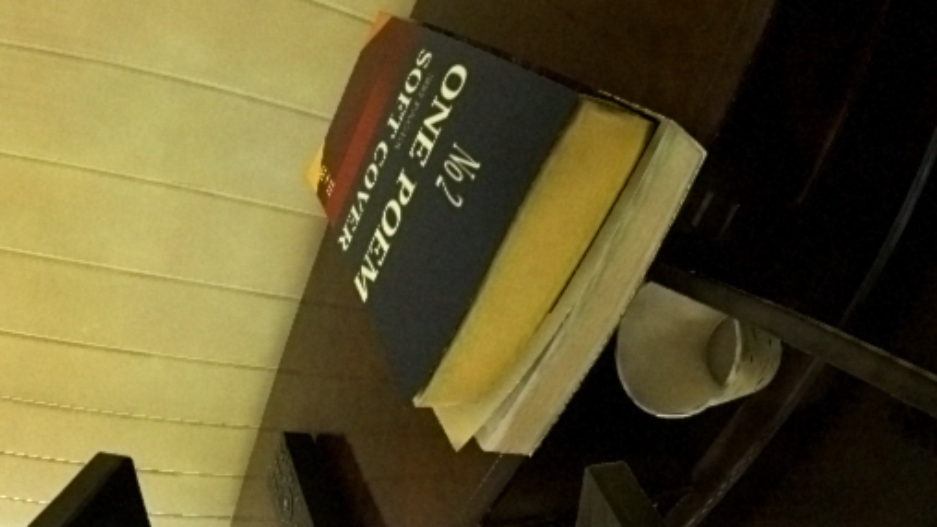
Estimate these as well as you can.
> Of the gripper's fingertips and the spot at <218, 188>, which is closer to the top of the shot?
The spot at <218, 188>.
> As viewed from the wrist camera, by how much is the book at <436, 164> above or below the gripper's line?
0.061 m up.
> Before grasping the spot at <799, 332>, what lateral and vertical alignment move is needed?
0.131 m right, 0.017 m up.
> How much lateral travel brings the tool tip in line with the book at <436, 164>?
0.020 m right.
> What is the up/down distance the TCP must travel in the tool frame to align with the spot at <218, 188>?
0.046 m up.
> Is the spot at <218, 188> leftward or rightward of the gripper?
Left.
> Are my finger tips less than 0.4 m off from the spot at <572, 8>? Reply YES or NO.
YES.
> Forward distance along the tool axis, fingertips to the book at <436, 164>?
Around 0.091 m.
